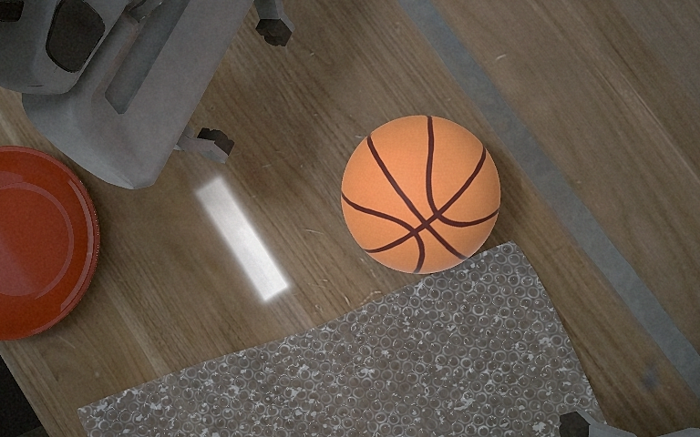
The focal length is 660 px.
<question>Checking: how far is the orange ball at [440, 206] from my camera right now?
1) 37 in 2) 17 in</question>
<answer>2) 17 in</answer>
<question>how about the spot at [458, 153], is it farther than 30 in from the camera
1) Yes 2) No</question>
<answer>2) No</answer>
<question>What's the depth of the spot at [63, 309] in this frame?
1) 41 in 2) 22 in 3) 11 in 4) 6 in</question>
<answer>2) 22 in</answer>
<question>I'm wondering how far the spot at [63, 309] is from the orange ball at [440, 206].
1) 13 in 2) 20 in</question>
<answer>1) 13 in</answer>
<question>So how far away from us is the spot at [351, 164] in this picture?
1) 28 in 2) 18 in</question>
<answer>2) 18 in</answer>
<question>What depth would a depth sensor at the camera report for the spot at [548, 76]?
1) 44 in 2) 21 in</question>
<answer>2) 21 in</answer>
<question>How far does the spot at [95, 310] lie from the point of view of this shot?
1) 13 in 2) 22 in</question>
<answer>2) 22 in</answer>
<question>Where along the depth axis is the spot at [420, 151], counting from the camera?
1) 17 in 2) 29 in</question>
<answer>1) 17 in</answer>
